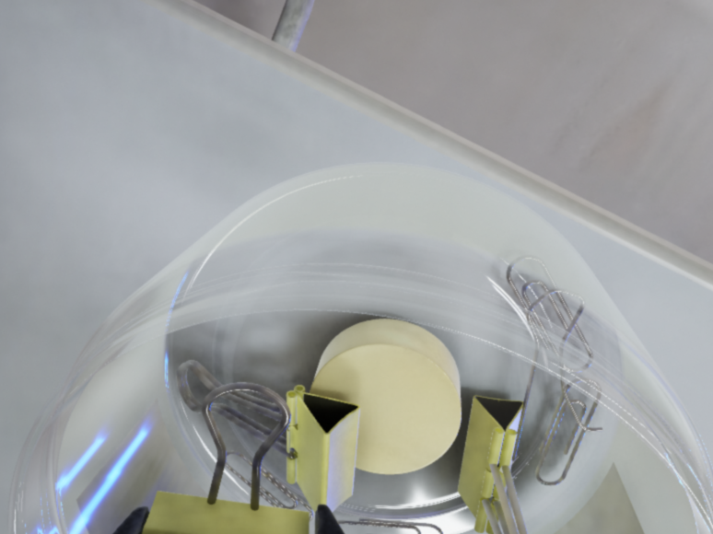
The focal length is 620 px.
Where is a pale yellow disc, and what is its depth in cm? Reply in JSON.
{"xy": [415, 423], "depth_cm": 12.8}
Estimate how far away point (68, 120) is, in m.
0.135
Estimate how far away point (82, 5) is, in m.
0.124
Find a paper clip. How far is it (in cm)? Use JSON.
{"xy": [399, 523], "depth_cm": 15.5}
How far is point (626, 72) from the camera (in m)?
0.160
